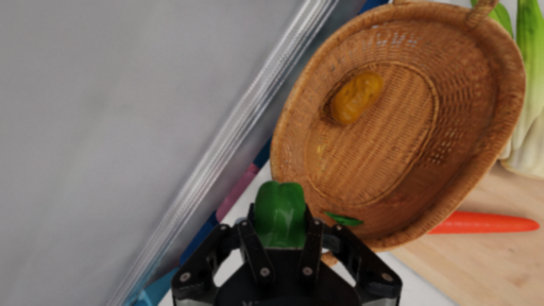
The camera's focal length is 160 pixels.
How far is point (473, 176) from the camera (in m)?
0.187
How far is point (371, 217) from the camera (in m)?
0.264
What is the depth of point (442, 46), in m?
0.237
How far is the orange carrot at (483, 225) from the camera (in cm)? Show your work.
Physical size ~ 2.8 cm
Endpoints: (483, 212), (483, 233)
Size in pixels = 233 - 212 = 21 px
Depth = focal length * physical size / size in pixels = 160 * 2.8 / 21 = 21.3 cm
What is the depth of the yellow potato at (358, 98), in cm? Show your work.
Physical size ~ 5.6 cm
Endpoints: (345, 85), (368, 108)
Size in pixels = sqrt((368 - 345)**2 + (108 - 85)**2) = 33 px
Depth = focal length * physical size / size in pixels = 160 * 5.6 / 33 = 27.2 cm
